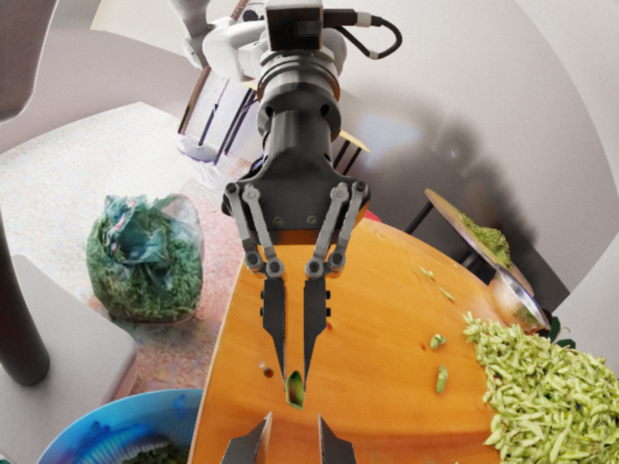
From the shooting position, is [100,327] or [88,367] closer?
[88,367]

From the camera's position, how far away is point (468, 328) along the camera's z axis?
0.375m

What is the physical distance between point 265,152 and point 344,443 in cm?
17.1

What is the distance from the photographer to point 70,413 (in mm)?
310

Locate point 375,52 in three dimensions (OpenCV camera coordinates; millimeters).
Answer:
(55, -150, 186)

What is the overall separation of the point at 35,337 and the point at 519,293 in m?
1.230

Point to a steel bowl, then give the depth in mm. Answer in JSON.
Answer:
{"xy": [508, 297], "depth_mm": 524}

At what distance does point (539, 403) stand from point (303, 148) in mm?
449

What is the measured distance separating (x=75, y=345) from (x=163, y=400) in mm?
450

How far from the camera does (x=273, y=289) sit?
140mm

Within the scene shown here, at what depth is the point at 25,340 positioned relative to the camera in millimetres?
252

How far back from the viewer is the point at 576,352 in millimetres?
280

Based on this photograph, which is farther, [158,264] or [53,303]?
[158,264]

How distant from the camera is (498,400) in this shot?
0.250 m

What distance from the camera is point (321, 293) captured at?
0.139 m

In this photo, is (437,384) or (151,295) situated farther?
(151,295)

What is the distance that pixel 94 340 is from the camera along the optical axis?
474 millimetres

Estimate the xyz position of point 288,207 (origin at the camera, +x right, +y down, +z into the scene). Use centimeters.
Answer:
(-1.2, -1.5, 15.9)
